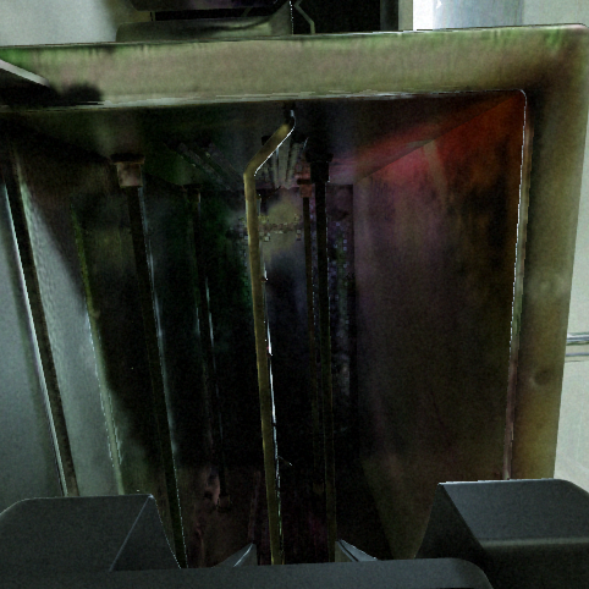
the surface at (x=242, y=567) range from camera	3.7 centimeters
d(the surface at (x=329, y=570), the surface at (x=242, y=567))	0.9 centimeters
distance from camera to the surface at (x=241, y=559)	11.0 centimeters
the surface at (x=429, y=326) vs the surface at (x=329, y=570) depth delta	16.3 centimeters
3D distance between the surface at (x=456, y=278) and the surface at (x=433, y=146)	6.9 centimeters
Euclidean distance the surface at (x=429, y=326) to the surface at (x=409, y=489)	12.8 centimeters
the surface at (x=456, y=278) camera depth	16.6 centimeters
